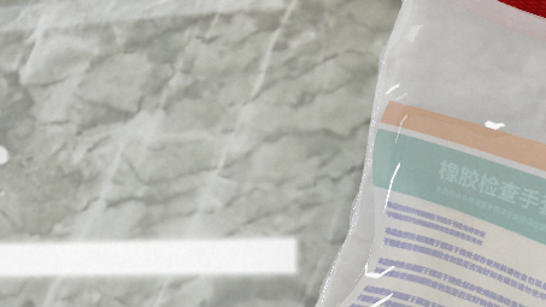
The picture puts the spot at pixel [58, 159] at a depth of twenty centimetres.
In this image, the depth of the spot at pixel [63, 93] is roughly twenty-one centimetres.
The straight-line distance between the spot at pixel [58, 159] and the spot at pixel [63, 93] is two centimetres.
